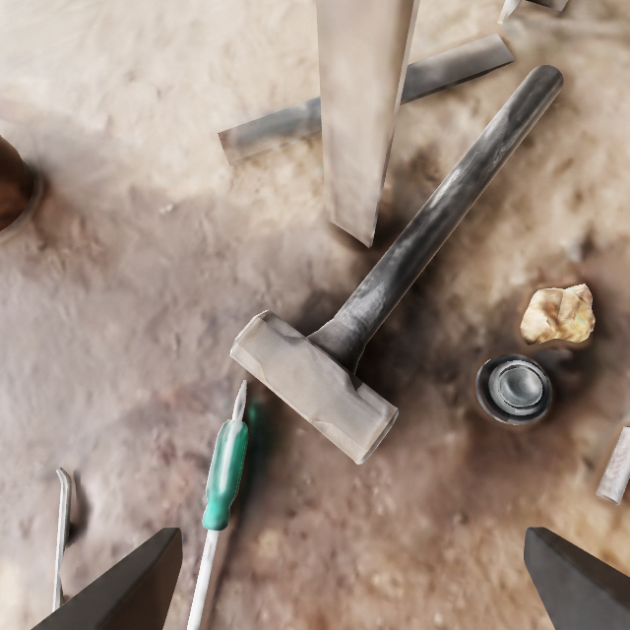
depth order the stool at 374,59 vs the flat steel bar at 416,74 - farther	flat steel bar
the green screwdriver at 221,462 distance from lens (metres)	0.22
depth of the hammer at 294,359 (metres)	0.21
